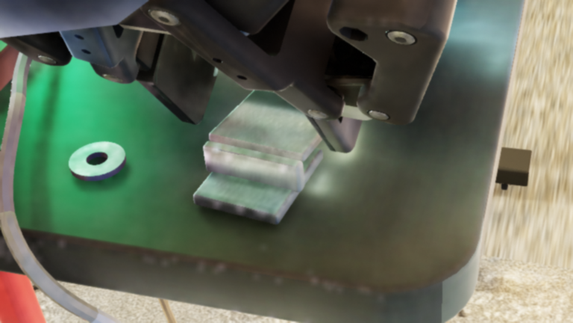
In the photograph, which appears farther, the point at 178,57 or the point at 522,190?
the point at 522,190

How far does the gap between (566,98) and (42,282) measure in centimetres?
160.1

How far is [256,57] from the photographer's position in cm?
20.4

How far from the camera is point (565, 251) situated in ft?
4.686

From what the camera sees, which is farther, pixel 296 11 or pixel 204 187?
pixel 204 187

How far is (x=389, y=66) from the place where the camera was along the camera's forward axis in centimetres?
19.1

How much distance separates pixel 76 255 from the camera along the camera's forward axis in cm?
27.5

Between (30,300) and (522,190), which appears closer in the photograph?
(30,300)

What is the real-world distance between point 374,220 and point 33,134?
123 millimetres

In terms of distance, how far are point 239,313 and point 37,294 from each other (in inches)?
12.60

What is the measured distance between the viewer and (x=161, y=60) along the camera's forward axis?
26.3 cm

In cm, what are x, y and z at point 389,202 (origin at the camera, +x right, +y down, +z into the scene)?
(3.0, 1.2, 27.5)

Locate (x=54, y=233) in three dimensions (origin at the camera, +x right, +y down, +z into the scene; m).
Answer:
(-0.068, 0.021, 0.275)

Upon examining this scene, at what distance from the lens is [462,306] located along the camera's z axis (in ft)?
0.861

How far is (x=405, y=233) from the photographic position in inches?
10.39

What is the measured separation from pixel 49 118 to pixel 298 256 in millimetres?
114

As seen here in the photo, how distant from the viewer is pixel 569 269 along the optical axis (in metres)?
1.398
